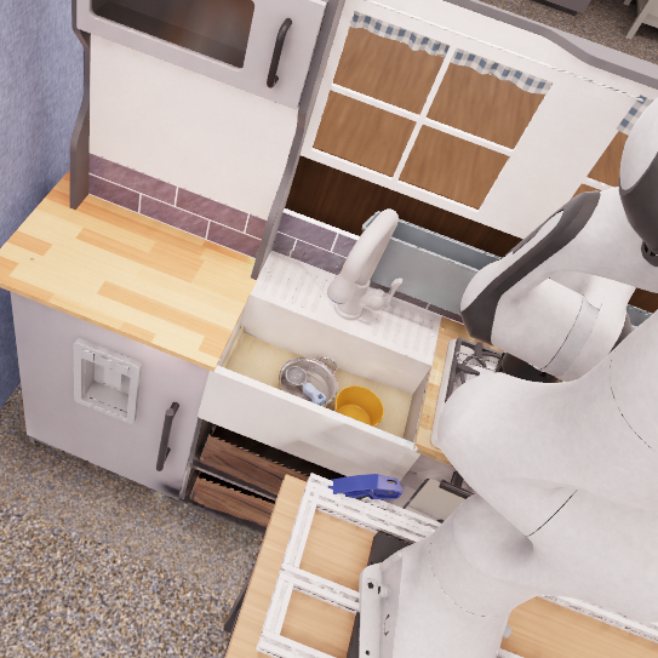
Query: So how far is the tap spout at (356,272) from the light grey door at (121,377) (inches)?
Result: Approximately 18.9 inches.
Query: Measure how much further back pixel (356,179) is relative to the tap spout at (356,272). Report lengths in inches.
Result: 11.3 inches behind.
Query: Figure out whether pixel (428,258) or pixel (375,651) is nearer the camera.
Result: Pixel (375,651) is nearer.
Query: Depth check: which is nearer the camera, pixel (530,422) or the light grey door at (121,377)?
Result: That's pixel (530,422).
